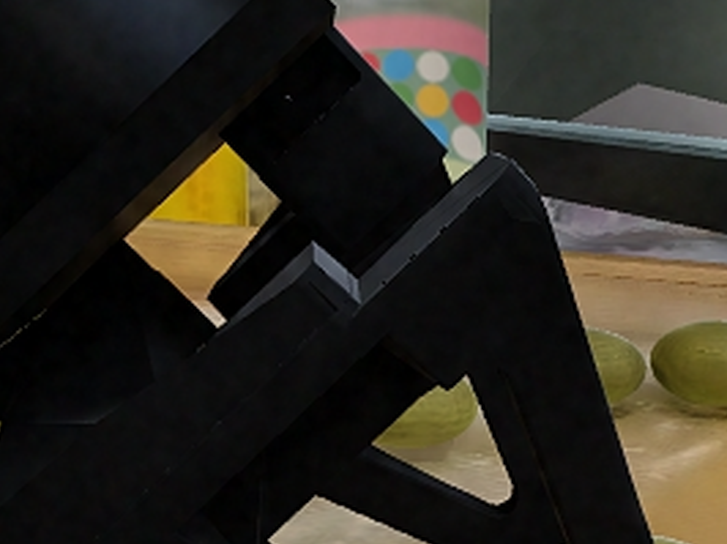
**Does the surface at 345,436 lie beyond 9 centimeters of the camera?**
Yes.

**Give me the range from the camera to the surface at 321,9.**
11.2 centimeters.

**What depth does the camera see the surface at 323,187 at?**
14.6 centimeters.

